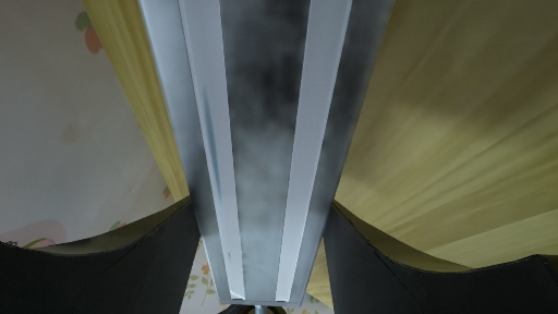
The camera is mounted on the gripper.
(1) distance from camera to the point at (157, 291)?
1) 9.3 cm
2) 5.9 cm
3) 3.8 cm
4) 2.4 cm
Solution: 1) 9.3 cm
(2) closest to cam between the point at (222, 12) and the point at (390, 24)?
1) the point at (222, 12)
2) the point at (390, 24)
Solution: 1) the point at (222, 12)
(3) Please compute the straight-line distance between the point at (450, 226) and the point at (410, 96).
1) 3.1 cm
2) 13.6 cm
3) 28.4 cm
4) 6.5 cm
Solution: 2) 13.6 cm
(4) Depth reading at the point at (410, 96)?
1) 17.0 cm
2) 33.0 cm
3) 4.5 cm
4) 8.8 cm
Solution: 1) 17.0 cm
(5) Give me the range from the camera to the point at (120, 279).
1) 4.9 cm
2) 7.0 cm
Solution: 2) 7.0 cm
